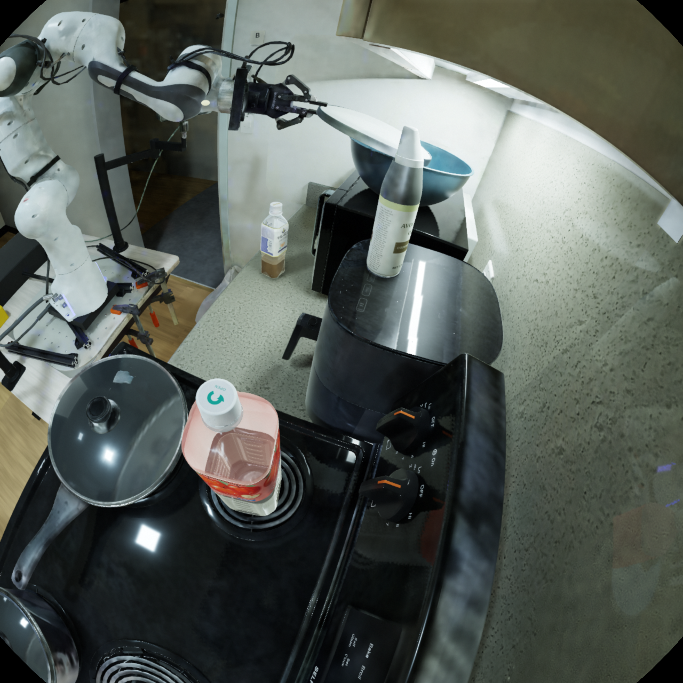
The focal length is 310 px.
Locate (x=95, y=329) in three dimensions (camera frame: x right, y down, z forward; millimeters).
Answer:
(-698, -34, 689)

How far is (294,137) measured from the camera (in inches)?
37.69

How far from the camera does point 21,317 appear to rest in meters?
0.581

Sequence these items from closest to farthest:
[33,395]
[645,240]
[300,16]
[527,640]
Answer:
1. [527,640]
2. [645,240]
3. [33,395]
4. [300,16]

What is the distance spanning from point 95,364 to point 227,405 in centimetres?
43.8

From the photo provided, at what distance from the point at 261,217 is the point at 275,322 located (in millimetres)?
743

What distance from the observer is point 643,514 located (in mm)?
110

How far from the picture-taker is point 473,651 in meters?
0.133

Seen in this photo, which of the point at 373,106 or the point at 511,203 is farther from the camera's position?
the point at 373,106

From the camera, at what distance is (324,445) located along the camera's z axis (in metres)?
0.516

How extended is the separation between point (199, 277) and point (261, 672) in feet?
7.098

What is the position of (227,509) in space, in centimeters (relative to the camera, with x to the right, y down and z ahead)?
(-17.5, 25.6, 40.6)

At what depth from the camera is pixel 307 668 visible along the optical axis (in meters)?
0.260

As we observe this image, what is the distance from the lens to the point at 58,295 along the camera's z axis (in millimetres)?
595

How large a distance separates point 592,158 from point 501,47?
27.8cm

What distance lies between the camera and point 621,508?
0.132 metres

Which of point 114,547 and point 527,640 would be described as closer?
point 527,640
